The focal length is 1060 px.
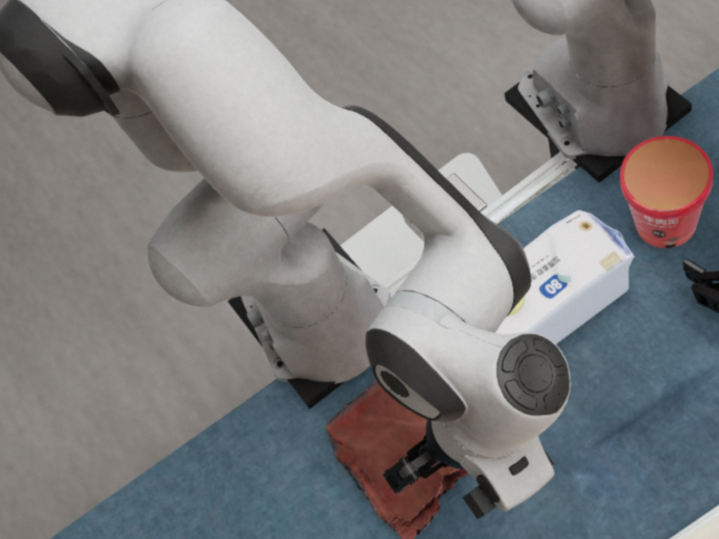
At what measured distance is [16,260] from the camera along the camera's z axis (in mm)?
2592

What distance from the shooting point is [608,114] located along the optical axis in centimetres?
137.9

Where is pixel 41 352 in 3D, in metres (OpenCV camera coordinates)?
(-0.728, 0.189, 2.445)

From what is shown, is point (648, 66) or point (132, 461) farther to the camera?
point (132, 461)

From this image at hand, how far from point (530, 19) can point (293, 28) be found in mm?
1645

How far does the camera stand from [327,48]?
8.791ft

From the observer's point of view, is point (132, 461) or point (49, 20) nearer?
point (49, 20)

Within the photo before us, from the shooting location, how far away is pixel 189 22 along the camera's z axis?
0.76 meters

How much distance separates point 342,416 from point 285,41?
1.57 metres

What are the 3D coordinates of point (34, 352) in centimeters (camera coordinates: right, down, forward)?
(-74.6, 19.0, 245.0)

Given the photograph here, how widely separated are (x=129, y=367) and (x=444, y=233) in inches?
61.33

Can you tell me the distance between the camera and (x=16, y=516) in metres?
2.26

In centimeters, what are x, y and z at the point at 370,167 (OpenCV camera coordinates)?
(0.9, -8.3, 86.3)

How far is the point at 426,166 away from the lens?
2.985 ft

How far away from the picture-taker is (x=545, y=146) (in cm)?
238.0

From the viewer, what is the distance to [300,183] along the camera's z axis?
81.3 centimetres

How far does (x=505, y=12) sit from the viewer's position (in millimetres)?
2595

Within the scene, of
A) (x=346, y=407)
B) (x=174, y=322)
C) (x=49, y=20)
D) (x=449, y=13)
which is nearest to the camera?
(x=49, y=20)

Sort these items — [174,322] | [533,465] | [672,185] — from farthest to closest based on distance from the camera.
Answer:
[174,322] > [672,185] > [533,465]

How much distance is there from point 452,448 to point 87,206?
1.82m

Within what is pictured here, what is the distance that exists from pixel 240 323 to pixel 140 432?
12.42 inches

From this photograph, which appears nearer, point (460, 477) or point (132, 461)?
point (460, 477)

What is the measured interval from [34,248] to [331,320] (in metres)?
1.52
